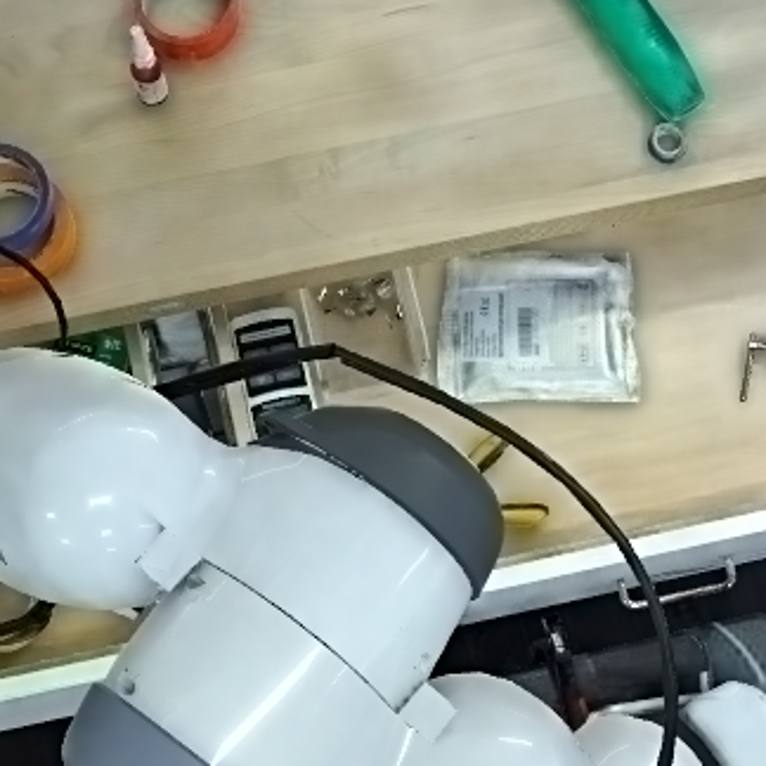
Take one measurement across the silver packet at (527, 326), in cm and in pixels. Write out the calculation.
Actual size ≈ 18.4 cm
Opposite edges: (439, 326), (633, 326)
Size in pixels = 633 - 439 = 194 px
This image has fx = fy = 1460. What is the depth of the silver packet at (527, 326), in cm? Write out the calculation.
Depth = focal length * actual size / size in pixels = 1460 * 18.4 / 194 = 138.5 cm
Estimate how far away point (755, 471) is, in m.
1.36
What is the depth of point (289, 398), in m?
1.34
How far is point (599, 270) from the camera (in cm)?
139.3
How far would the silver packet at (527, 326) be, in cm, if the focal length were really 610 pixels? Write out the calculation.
Depth = focal length * actual size / size in pixels = 610 * 18.4 / 194 = 57.9 cm
